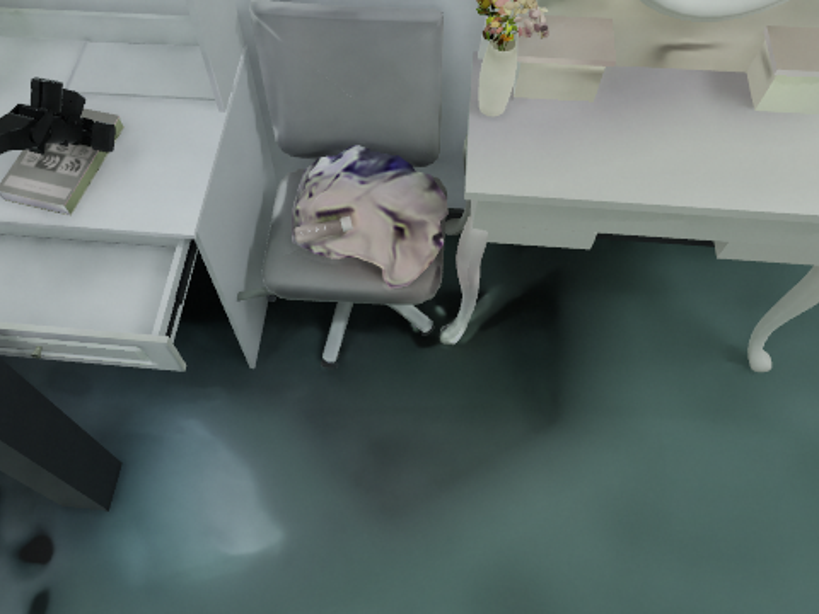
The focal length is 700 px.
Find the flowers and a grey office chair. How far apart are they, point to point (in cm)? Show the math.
Flowers: pixel (529, 26), depth ≈ 141.7 cm
Grey office chair: pixel (365, 72), depth ≈ 177.1 cm
Gap in the image plane ≈ 33.0 cm
Depth gap = 177.1 − 141.7 = 35.4 cm
Total distance = √(gap in the image plane² + depth gap²) = √(33.0² + 35.4²) = 48.4 cm
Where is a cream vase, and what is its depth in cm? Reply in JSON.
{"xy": [495, 82], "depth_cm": 157.5}
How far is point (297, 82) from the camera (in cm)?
181.4
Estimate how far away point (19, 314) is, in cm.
159.7
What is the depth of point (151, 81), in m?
1.751
